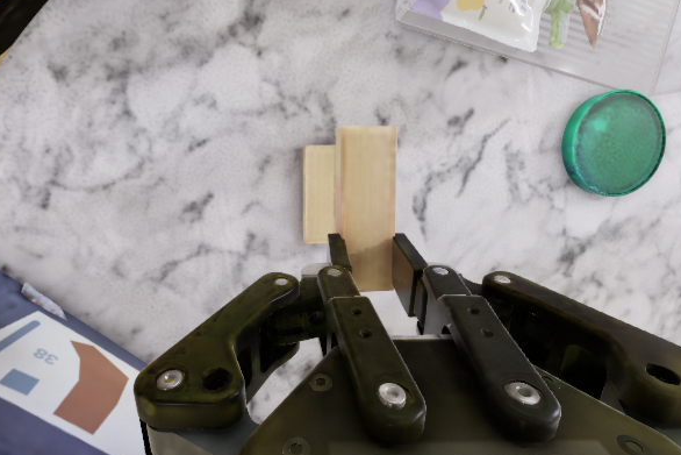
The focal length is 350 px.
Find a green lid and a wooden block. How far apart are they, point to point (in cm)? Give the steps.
Green lid: at (595, 148), depth ≈ 29.9 cm
Wooden block: at (377, 178), depth ≈ 15.6 cm
Difference across the image ≈ 21.7 cm
Depth difference = 29.9 − 15.6 = 14.3 cm
Total distance = √(difference across the image² + depth difference²) = √(21.7² + 14.3²) = 26.0 cm
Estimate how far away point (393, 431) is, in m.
0.063
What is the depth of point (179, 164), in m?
0.265
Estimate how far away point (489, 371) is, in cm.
7.3
